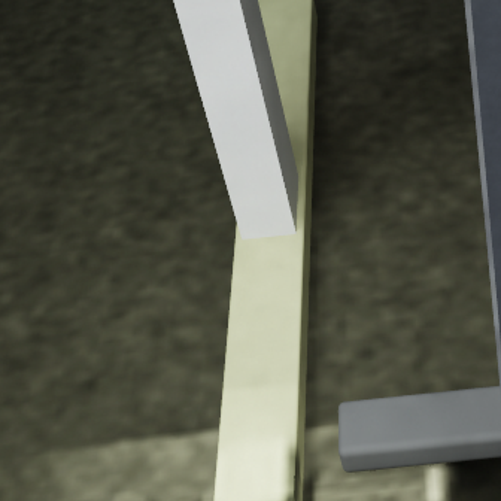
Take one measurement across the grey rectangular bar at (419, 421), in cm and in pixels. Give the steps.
Actual size ≈ 5.9 cm
Edge pixels: (416, 393), (424, 465)
Size in pixels = √((424 − 416)² + (465 − 393)²) = 72 px
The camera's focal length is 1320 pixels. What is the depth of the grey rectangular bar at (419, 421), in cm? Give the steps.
Distance from the camera = focal length × actual size / size in pixels = 1320 × 5.9 / 72 = 108.2 cm
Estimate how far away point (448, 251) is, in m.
1.214
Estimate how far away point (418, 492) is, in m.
1.045
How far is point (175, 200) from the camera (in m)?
1.300
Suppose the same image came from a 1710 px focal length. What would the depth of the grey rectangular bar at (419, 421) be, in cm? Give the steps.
Distance from the camera = focal length × actual size / size in pixels = 1710 × 5.9 / 72 = 140.1 cm
